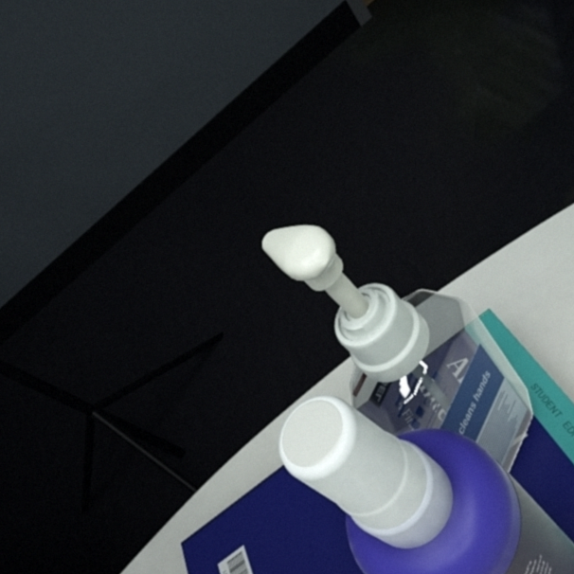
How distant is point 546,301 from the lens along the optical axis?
378 millimetres

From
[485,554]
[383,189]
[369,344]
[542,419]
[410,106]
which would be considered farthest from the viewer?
[410,106]

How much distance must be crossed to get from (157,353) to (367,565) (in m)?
1.67

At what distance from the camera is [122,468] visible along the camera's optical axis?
161.0cm

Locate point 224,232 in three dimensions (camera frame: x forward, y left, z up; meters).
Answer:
(1.914, 0.187, 0.163)

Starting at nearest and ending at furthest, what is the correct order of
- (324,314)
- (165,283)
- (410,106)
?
(324,314)
(410,106)
(165,283)

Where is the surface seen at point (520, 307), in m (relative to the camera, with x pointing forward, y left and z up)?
(0.387, -0.150, -0.013)

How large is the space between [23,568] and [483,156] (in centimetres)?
155.0

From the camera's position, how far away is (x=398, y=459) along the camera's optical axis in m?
0.14

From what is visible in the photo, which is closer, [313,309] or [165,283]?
[313,309]

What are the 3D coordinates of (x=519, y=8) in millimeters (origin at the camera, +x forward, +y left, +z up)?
(1682, -635, 759)

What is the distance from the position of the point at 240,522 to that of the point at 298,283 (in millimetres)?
1242

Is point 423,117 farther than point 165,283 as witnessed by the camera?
No

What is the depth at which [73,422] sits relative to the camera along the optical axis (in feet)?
6.02

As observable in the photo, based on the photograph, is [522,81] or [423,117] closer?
[522,81]

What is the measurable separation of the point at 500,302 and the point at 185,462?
1.23 metres

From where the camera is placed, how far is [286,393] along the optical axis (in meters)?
1.43

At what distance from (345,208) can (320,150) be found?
0.947ft

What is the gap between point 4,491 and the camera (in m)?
1.85

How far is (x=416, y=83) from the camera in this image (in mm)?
1764

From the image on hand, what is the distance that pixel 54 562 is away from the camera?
1.57 m

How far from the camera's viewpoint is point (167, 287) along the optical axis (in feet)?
6.33

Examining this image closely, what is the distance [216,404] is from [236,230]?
57.3 cm
